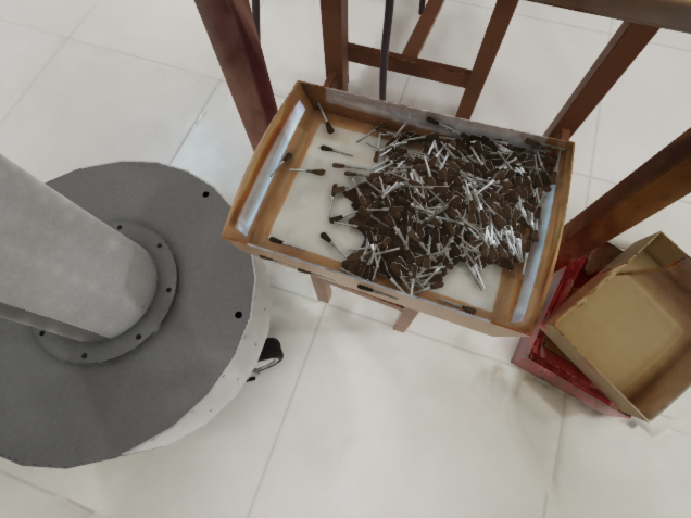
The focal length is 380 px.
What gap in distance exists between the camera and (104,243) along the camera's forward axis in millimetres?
528

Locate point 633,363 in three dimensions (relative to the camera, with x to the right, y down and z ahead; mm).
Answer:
(626, 226, 828)

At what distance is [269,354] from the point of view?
807mm

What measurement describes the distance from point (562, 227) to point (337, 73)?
0.867 metres

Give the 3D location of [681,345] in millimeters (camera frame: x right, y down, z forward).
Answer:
(735, 190, 834)

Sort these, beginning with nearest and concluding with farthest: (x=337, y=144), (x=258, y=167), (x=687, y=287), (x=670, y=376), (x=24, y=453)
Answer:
(x=258, y=167) → (x=337, y=144) → (x=24, y=453) → (x=670, y=376) → (x=687, y=287)

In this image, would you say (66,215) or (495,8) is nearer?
(66,215)

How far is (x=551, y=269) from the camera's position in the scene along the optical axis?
38.0 centimetres

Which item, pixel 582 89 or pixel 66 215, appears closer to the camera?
pixel 66 215

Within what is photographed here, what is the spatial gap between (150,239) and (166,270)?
7.1cm

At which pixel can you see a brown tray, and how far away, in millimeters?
(301, 125), 498 millimeters

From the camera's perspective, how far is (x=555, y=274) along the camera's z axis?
950 mm

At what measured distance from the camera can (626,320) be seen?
0.847m

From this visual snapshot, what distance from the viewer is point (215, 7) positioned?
48.1cm

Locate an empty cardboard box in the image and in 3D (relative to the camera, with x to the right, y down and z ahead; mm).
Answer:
(628, 311), at (631, 116, 851)

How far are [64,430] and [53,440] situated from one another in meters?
0.019

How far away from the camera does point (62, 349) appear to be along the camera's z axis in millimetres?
615

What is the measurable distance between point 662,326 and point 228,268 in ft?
3.053

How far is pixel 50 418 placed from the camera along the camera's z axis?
0.588m
